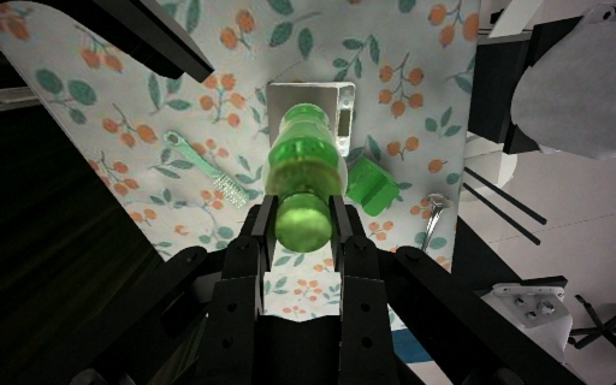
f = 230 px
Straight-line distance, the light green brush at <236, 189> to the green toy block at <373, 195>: 8.9in.
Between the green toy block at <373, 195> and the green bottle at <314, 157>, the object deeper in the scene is the green toy block.
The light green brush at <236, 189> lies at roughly 15.6in from the camera.
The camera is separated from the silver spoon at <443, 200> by 15.6in.
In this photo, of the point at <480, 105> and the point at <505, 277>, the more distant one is the point at <505, 277>.
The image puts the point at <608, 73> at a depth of 9.3in.
